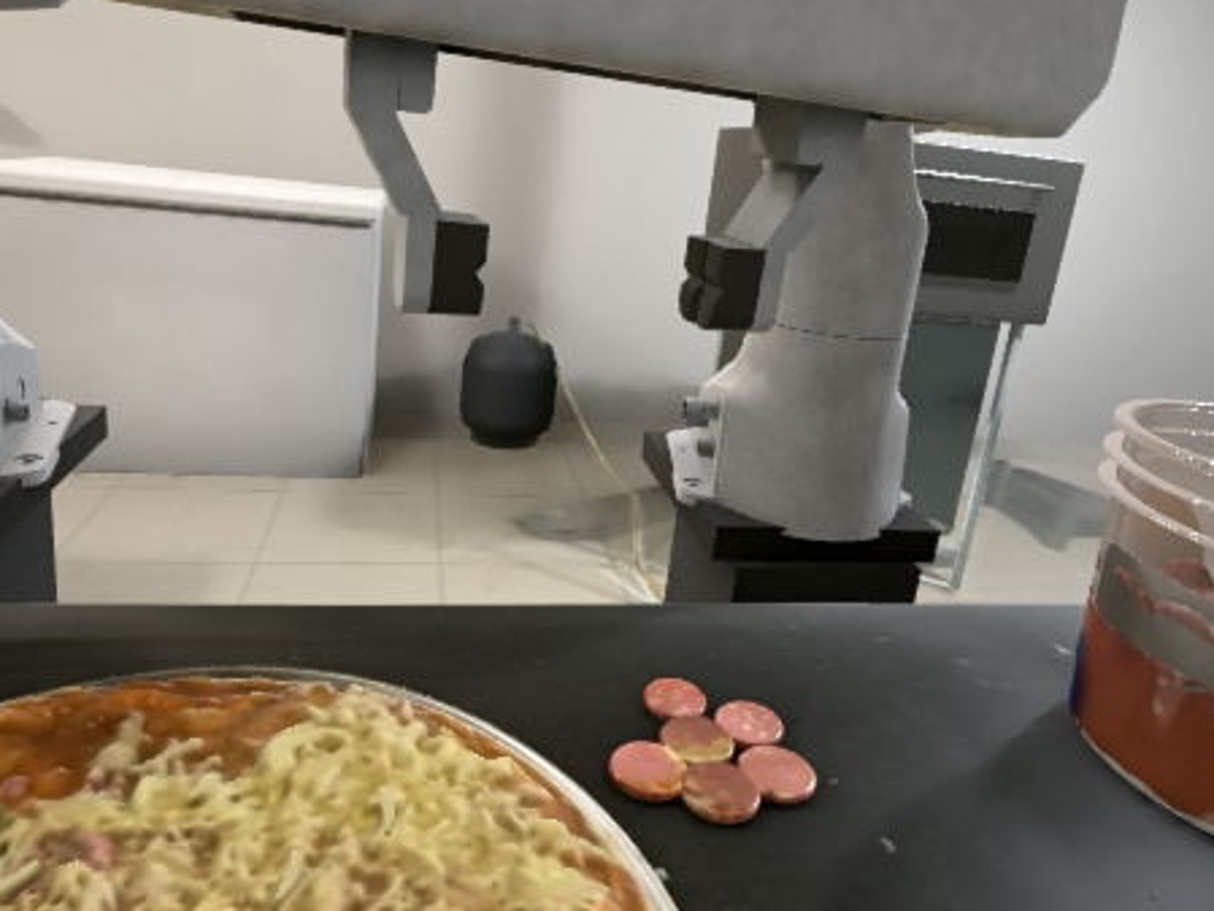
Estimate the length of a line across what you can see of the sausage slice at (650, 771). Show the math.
Physical span ≈ 3.0 cm
Opposite edges: (611, 763), (681, 778)
Apparent span = √((681 − 611)² + (778 − 763)²) = 72 px
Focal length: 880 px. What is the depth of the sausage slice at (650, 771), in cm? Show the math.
Distance = focal length × physical span / apparent span = 880 × 3.0 / 72 = 36.7 cm
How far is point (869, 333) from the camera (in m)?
0.583
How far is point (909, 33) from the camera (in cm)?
16.0
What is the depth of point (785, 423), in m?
0.604
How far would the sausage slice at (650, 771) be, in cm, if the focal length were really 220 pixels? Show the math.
Distance = focal length × physical span / apparent span = 220 × 3.0 / 72 = 9.2 cm
